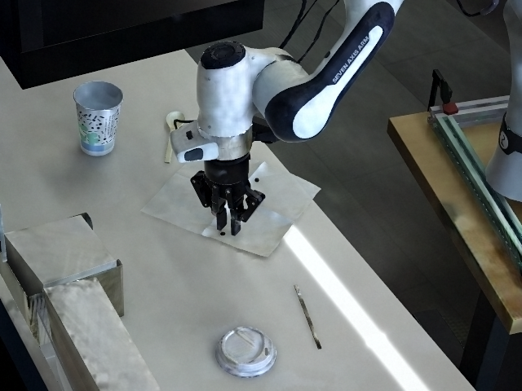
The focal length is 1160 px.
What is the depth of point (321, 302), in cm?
190.5
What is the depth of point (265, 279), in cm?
193.6
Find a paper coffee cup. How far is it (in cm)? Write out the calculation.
Position in the image: (99, 137)
Endpoints: (98, 80), (98, 155)
Span in pixels = 155 − 80 = 75 px
Physical span ≈ 13.8 cm
Distance from the camera = focal length × physical span / span in pixels = 1160 × 13.8 / 75 = 213.4 cm
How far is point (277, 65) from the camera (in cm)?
180.3
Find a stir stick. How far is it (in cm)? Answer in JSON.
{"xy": [319, 347], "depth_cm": 182.8}
